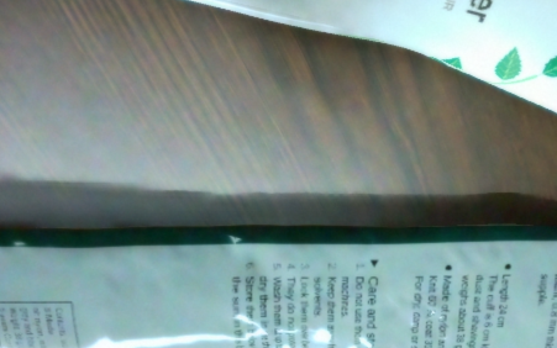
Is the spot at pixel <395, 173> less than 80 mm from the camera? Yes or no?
no
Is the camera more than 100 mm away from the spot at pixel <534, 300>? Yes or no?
yes
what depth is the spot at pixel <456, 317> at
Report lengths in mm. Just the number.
177
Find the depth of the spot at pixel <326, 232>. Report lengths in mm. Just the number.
177
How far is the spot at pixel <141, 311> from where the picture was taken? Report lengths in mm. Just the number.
181
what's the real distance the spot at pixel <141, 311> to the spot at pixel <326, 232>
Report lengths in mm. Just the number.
52
